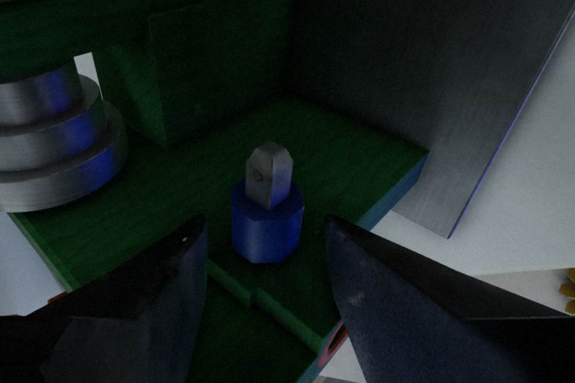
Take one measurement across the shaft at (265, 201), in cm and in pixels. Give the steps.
Physical size ~ 2.0 cm
Opposite edges: (231, 201), (303, 201)
Size in the image = 303 - 231 = 72 px
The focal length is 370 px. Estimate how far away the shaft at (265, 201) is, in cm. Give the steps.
Distance = focal length * physical size / size in the image = 370 * 2.0 / 72 = 10.3 cm
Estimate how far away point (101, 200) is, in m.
0.13
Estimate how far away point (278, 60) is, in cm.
18.4
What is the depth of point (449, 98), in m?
0.14
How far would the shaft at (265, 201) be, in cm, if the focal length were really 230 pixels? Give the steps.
Distance = focal length * physical size / size in the image = 230 * 2.0 / 72 = 6.4 cm
